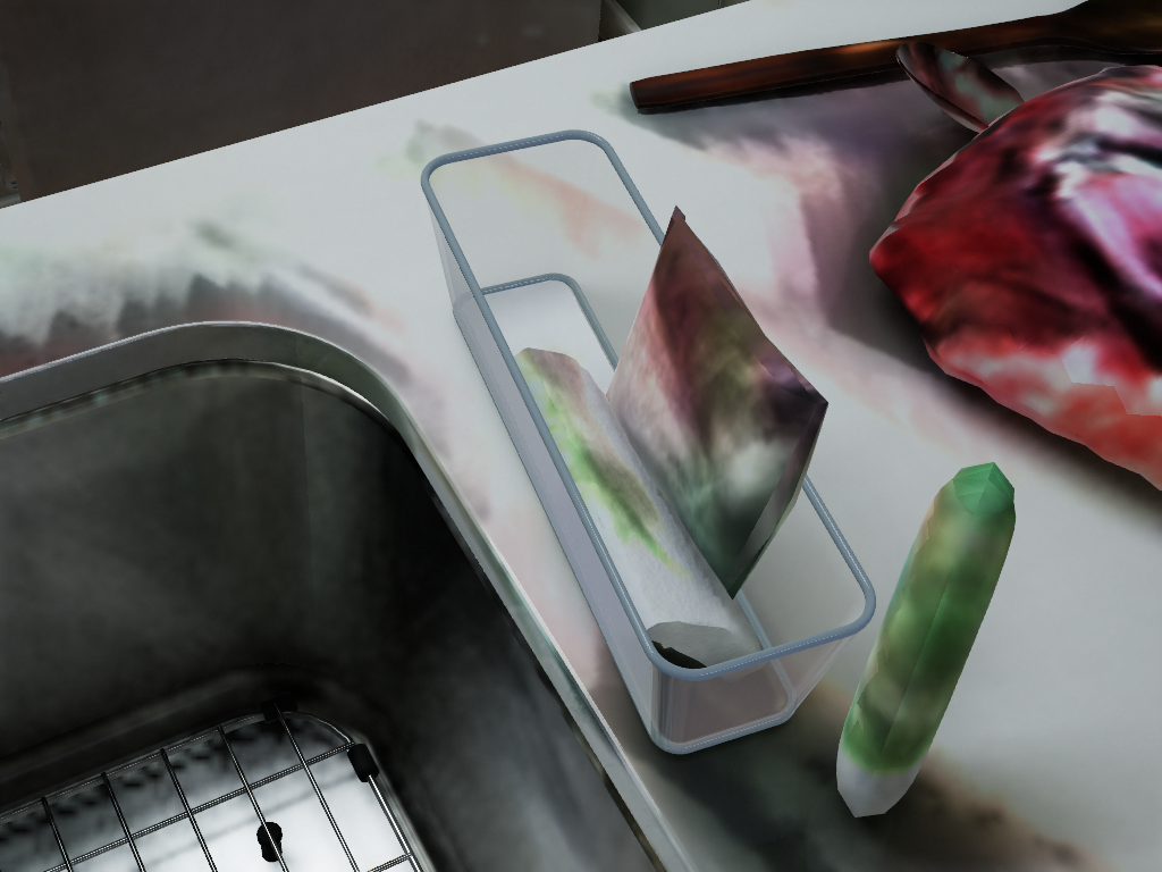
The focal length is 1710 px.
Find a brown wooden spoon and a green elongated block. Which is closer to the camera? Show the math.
Brown wooden spoon: at (1101, 27), depth ≈ 78.2 cm
Green elongated block: at (895, 675), depth ≈ 47.4 cm
Compare the depths: 47.4 < 78.2
Answer: green elongated block
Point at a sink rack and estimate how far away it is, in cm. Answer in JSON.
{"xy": [267, 838], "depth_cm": 74.3}
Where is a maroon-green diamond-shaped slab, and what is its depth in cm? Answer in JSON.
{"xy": [704, 399], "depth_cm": 52.2}
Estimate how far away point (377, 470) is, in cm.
66.7
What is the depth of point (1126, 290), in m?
0.601
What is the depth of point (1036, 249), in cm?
61.7
